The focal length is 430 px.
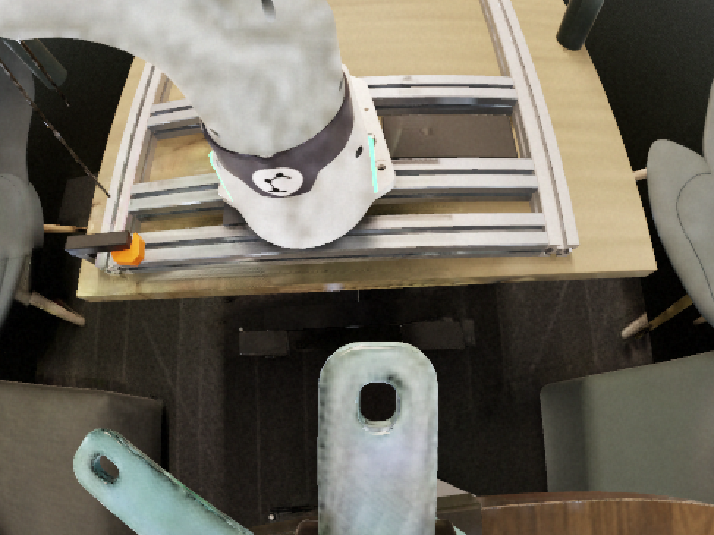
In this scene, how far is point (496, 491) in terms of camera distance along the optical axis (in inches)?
42.64

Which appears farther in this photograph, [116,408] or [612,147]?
[116,408]

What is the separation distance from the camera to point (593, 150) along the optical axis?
1.575 ft

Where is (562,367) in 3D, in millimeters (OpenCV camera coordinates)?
(628, 299, 1188)

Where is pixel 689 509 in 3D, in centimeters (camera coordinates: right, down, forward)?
(16.9, 12.0, 14.6)

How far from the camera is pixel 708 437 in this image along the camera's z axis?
0.753 metres

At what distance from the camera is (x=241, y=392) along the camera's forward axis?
1.224m

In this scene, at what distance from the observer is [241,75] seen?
212mm

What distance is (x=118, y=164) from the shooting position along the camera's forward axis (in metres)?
0.481

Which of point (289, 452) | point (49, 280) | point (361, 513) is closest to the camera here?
point (361, 513)

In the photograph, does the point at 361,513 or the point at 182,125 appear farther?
the point at 182,125

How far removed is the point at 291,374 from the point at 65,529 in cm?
77.9

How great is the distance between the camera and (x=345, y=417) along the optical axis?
0.240 ft

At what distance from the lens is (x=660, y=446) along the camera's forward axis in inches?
30.08

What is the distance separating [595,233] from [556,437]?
2.466ft

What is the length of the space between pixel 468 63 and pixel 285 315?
84.6cm

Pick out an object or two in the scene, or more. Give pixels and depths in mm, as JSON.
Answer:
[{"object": "small teal measuring cup", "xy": [358, 460], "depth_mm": 72}]

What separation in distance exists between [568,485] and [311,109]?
3.425 feet
